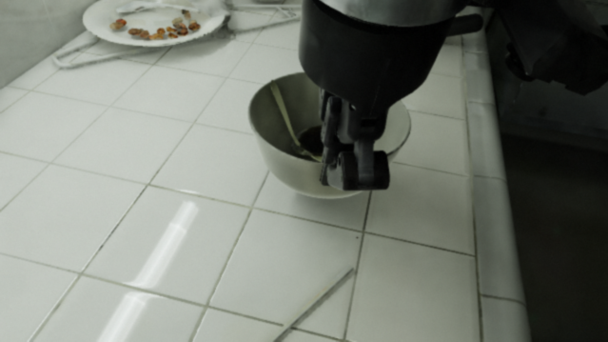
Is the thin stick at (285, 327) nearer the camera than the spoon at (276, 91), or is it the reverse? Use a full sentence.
Comparing the thin stick at (285, 327) with the spoon at (276, 91), the nearer to the camera is the thin stick.

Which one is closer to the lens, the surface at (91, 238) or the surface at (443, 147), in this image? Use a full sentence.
The surface at (91, 238) and the surface at (443, 147) differ in depth, and the closer of them is the surface at (91, 238).

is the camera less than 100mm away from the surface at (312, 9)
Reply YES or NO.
NO.

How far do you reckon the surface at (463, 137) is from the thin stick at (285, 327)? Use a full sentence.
The straight-line distance between the surface at (463, 137) and the thin stick at (285, 327) is 330mm.

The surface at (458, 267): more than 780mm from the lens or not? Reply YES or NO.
NO.

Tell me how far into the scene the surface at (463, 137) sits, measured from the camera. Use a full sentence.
The distance between the lens and the surface at (463, 137) is 533mm.

